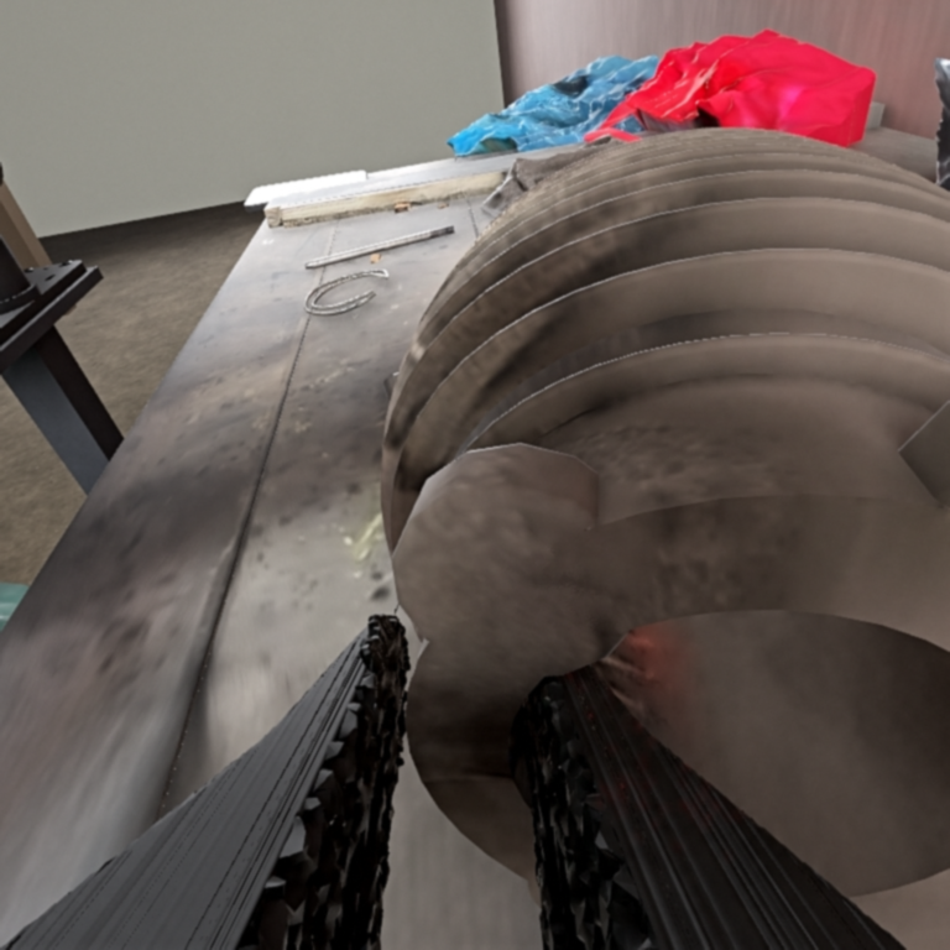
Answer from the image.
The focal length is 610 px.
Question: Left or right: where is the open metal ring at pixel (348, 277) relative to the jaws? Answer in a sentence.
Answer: Compared with the jaws, the open metal ring at pixel (348, 277) is off to the left.

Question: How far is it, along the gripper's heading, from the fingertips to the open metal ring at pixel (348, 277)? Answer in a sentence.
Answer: Along the tool axis, the open metal ring at pixel (348, 277) sits beyond the tool tip by 42.0 centimeters.

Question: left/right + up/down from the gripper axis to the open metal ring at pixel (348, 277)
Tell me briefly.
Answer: Move 9.4 centimeters to the left and 2.4 centimeters down.

